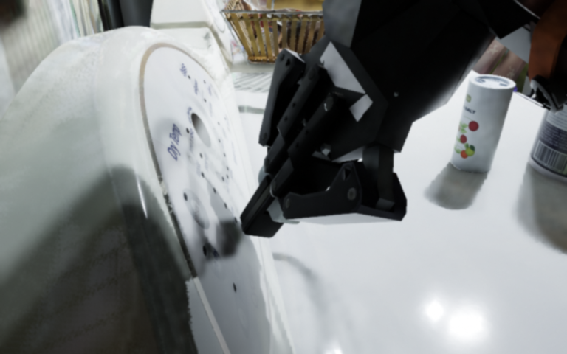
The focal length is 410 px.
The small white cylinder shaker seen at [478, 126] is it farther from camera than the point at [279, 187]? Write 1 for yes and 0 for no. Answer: 1
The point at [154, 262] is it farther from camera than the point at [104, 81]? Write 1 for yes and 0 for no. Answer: 0
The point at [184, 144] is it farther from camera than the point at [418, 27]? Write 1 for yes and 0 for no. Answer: 1
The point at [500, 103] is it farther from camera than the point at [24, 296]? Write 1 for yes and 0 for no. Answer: 1
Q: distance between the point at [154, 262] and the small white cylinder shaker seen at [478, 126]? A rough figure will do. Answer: 36cm
